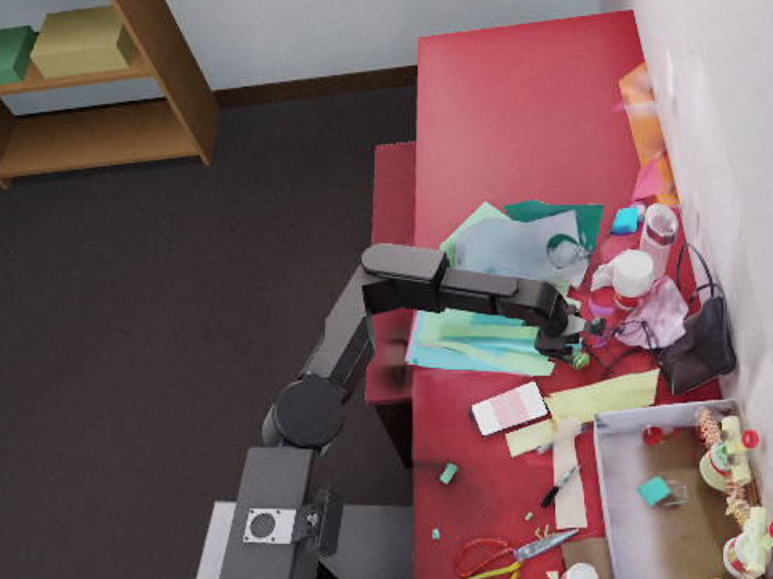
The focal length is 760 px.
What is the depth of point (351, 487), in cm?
230.5
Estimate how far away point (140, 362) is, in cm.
264.5
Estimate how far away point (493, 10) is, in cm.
291.0
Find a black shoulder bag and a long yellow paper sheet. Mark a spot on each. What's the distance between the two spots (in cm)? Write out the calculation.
Black shoulder bag: pixel (706, 351), depth ≈ 142.9 cm
Long yellow paper sheet: pixel (592, 399), depth ≈ 149.7 cm
Offset in the image plane ≈ 22.2 cm
Depth offset = 149.7 − 142.9 = 6.8 cm
Straight-line distance = √(offset in the image plane² + depth offset²) = √(22.2² + 6.8²) = 23.2 cm
